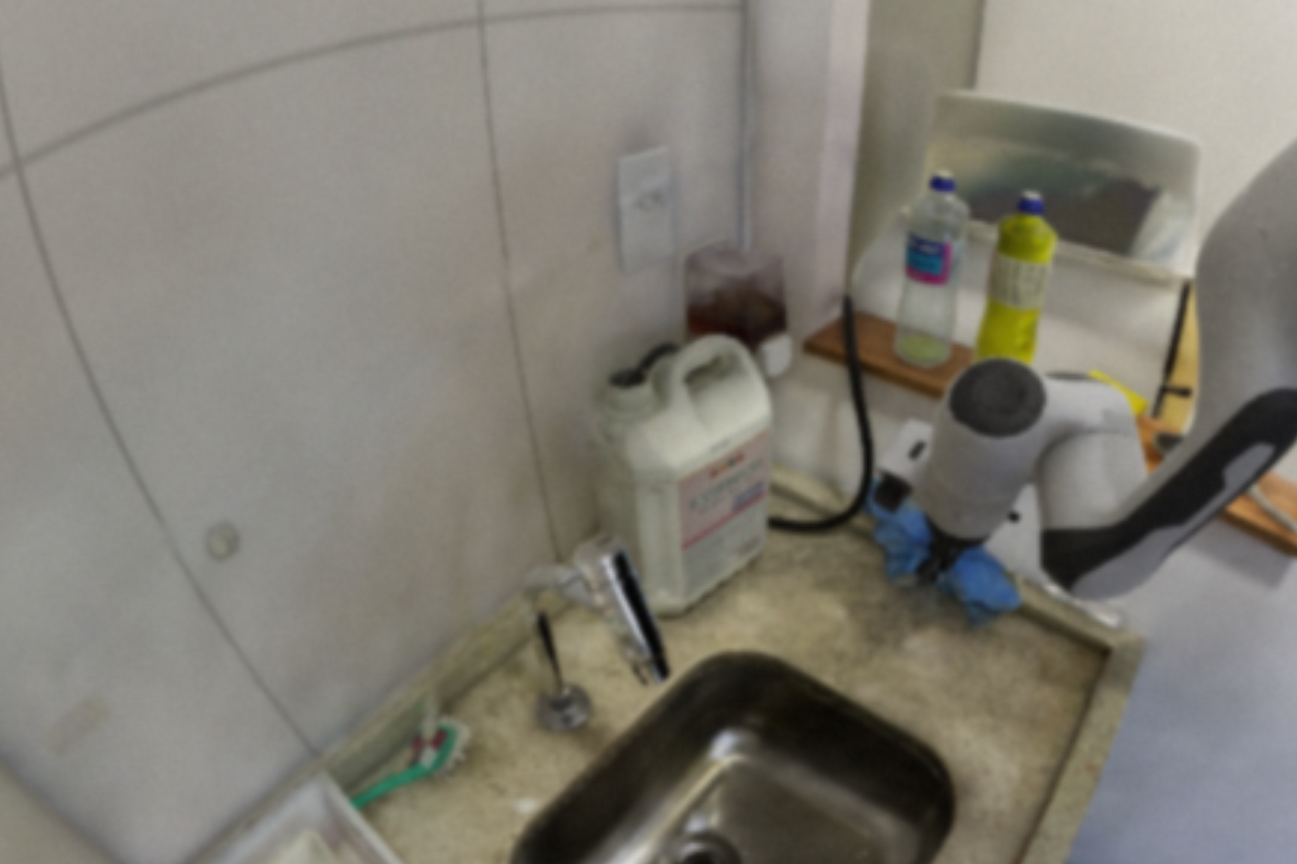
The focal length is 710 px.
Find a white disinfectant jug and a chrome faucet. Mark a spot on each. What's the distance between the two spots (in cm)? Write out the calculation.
White disinfectant jug: at (694, 485), depth ≈ 65.9 cm
Chrome faucet: at (617, 575), depth ≈ 42.5 cm
Offset across the image ≈ 7.8 cm
Depth offset = 65.9 - 42.5 = 23.4 cm
Straight-line distance = √(offset across the image² + depth offset²) = √(7.8² + 23.4²) = 24.7 cm
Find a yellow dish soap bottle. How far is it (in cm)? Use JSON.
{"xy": [1026, 261], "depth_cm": 59.8}
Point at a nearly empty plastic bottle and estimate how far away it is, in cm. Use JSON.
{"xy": [924, 240], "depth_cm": 64.7}
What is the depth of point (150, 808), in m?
0.411
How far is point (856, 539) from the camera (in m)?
0.881
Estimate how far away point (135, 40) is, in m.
0.218
